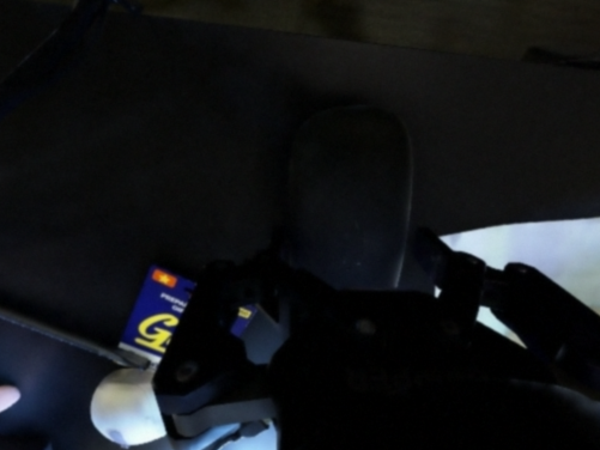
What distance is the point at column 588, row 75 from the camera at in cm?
13.8
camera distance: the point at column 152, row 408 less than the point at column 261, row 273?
no
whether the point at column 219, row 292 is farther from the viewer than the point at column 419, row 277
no
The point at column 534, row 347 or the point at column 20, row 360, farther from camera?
point at column 20, row 360
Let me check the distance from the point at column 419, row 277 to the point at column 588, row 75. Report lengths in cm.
17.2
